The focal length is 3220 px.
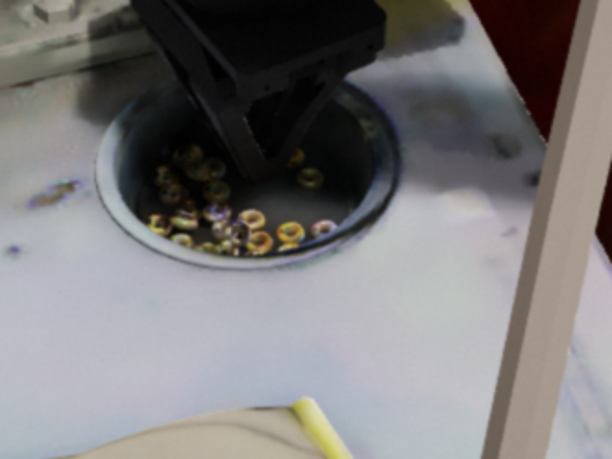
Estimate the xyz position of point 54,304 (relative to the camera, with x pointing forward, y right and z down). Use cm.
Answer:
(122.3, -9.5, 2.8)

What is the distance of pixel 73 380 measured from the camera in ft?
3.918

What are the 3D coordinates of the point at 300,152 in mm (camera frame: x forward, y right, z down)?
(1311, -2, -31)

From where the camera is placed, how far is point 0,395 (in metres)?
1.189

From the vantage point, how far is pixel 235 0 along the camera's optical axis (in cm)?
120.6

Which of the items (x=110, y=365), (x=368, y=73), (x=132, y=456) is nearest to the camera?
(x=132, y=456)

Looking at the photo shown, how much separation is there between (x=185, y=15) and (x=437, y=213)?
129mm

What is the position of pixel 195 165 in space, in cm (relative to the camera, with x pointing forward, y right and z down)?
(130.2, -4.5, -2.6)

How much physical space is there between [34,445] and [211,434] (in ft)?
0.278

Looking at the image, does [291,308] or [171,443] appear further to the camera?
[291,308]

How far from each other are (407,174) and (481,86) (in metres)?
0.061

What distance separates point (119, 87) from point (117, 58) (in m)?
0.018

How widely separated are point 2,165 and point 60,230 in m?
0.045

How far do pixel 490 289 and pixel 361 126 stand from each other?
10.2 cm

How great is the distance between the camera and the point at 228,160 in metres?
1.313

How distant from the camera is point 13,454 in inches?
45.98

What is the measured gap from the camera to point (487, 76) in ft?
4.319

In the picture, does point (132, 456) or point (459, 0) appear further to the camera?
point (459, 0)

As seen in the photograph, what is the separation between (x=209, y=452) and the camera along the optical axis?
3.637 feet

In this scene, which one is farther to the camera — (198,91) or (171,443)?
(198,91)

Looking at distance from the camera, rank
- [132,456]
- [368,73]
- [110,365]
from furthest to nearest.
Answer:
[368,73]
[110,365]
[132,456]

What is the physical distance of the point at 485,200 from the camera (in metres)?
1.263

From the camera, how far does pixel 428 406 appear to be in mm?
1184
